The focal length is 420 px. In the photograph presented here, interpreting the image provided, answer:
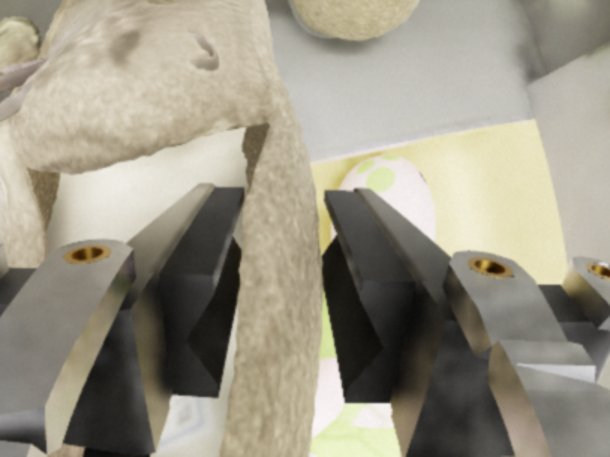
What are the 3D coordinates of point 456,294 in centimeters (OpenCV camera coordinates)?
(1.7, 0.7, 4.5)

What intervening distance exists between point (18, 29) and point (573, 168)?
0.259 metres

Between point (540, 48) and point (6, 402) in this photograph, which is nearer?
point (6, 402)

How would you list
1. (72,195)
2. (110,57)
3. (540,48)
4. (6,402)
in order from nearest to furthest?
(6,402), (110,57), (72,195), (540,48)

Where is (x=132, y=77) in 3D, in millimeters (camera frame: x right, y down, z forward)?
(-35, -32, 79)

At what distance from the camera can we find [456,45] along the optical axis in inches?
8.96

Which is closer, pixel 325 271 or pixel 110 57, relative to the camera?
pixel 110 57

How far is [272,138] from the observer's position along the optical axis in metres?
0.098

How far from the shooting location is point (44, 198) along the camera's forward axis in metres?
0.121

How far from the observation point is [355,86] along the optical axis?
0.724 ft

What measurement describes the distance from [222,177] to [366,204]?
59 mm

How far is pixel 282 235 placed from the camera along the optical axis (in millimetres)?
87

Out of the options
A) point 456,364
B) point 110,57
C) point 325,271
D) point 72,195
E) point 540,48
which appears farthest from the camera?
point 540,48

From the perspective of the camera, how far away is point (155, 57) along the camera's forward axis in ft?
0.270

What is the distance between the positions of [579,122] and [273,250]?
0.653 feet

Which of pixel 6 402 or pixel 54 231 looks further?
pixel 54 231

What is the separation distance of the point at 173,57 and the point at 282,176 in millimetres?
36

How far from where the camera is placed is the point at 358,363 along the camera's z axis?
0.063 m

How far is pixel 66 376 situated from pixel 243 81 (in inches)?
3.39

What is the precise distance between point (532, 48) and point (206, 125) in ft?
0.802

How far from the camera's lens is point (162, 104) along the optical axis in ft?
0.267

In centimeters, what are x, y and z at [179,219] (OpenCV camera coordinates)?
(-2.3, -0.2, 7.5)

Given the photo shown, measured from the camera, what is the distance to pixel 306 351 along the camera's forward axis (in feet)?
0.282
